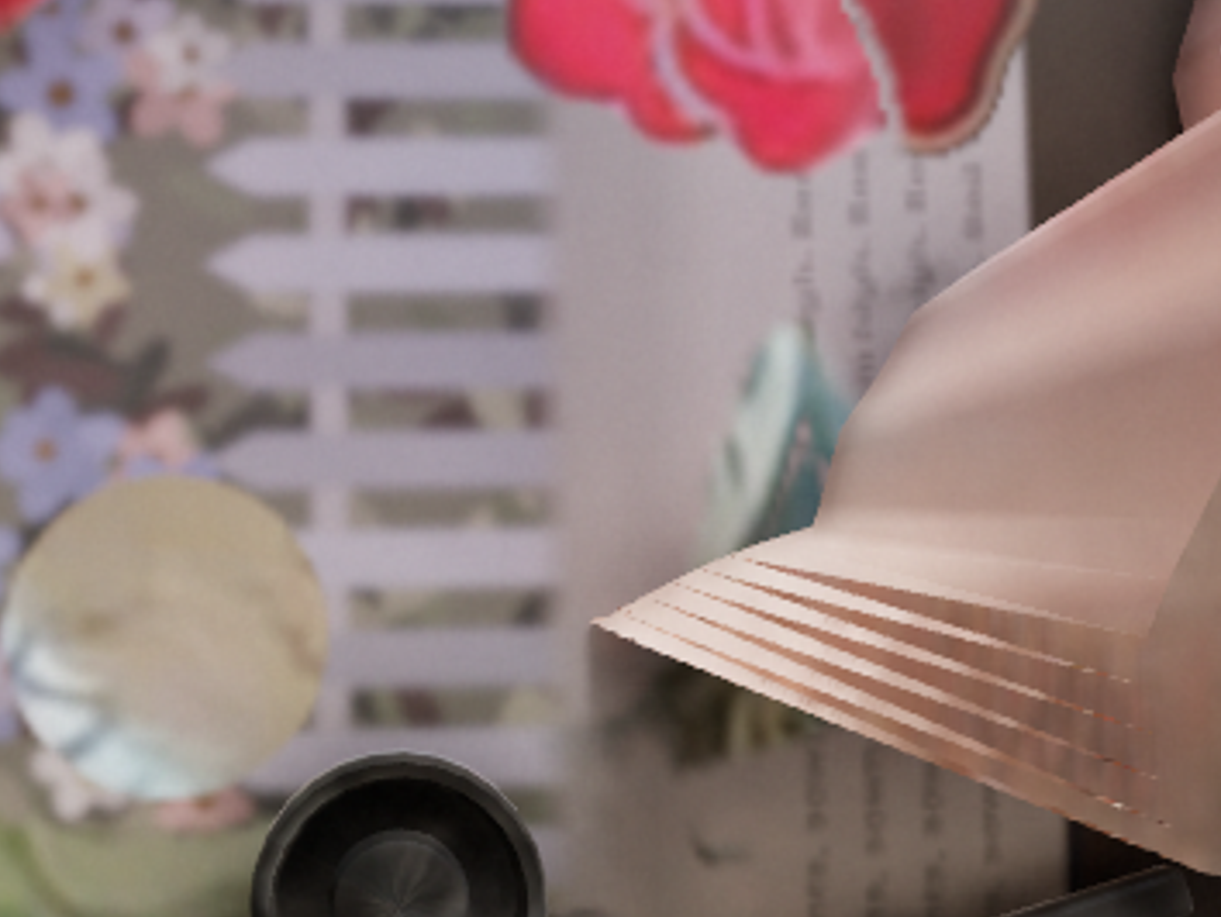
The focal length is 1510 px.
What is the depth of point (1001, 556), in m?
0.087
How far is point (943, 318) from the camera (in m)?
0.129
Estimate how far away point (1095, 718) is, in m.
0.073
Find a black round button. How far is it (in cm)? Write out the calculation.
Pixel: (363, 891)
Edges: (249, 903), (547, 903)
Size in pixels = 547 - 249 = 298 px
Physical size ≈ 2.6 cm
Distance = focal length × physical size / size in pixels = 1510 × 2.6 / 298 = 13.2 cm
